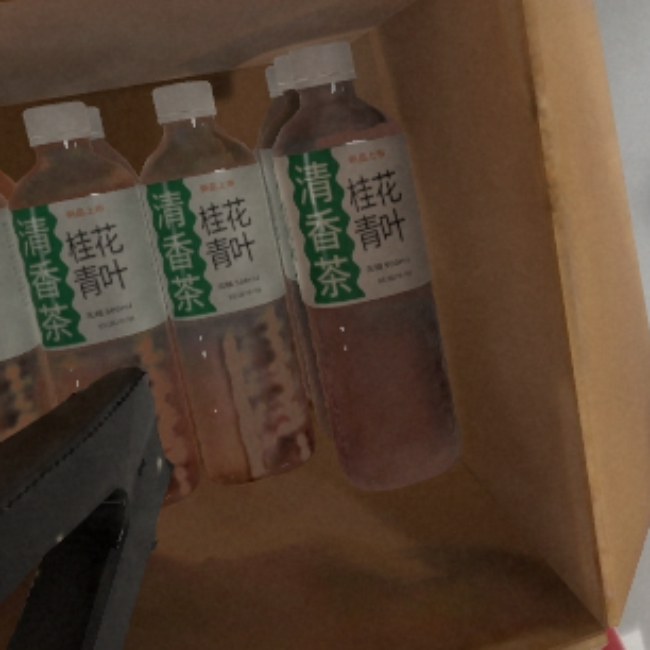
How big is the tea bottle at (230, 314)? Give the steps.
Real span ≈ 18.4 cm
Endpoints: (187, 119), (267, 479)
Span in the image = √((267 − 187)² + (479 − 119)²) = 369 px
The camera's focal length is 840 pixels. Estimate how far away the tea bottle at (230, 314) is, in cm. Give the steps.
Depth = focal length × real span / span in the image = 840 × 18.4 / 369 = 41.9 cm
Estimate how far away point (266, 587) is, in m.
0.35
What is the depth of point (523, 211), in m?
0.26
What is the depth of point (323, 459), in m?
0.47
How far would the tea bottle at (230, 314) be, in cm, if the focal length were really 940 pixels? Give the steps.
Depth = focal length × real span / span in the image = 940 × 18.4 / 369 = 46.9 cm
